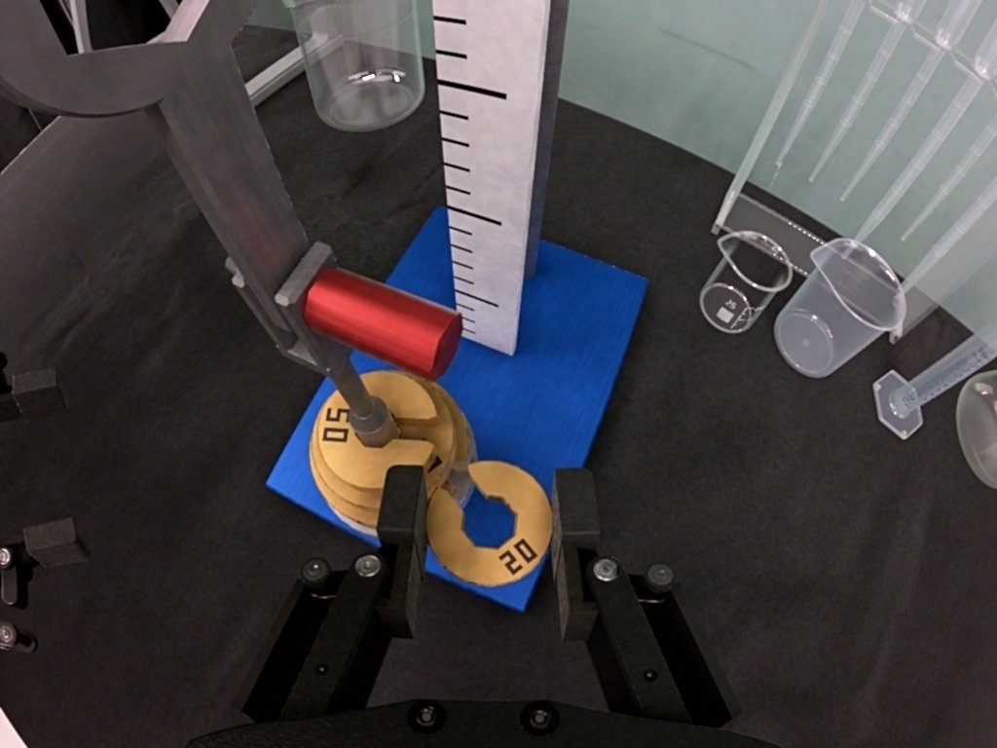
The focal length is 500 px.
Robot, how far are your fingertips from the clear graduated cylinder at (892, 401) (cm)? Round it. Tell me briefly. Approximately 28 centimetres.
how far the plastic measuring beaker at (833, 334) from gripper fingers
(Unit: cm) Round it. Tell me briefly. About 21 centimetres from the plastic measuring beaker at (833, 334).
What distance lies between the clear pipette stand at (740, 205) and the tips of the gripper (cm)? Round it. Tell me briefly. Close to 28 centimetres.
How far is the stem from me, looking through this camera (cm)? Round it. Tell me briefly. The stem sits about 13 centimetres away.
If you want to line up with the stem, is it a left or a right move? Tell me briefly. Should be left.
